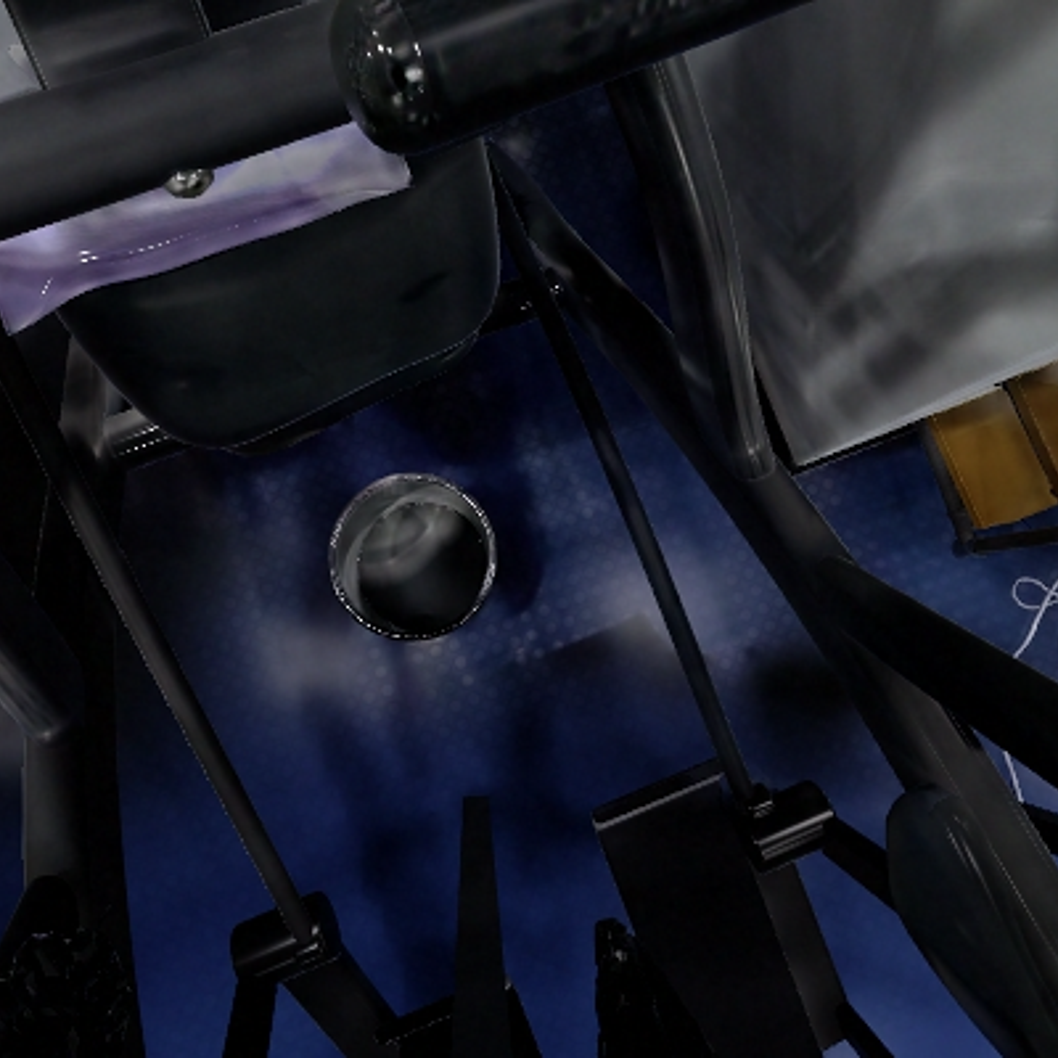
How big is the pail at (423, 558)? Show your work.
True size ≈ 23.9 cm
Edge pixels: (328, 558), (497, 558)
Size in the image = 497 − 328 = 169 px
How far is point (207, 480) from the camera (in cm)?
141.2
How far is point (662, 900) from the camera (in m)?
1.05
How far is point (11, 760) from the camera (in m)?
1.34
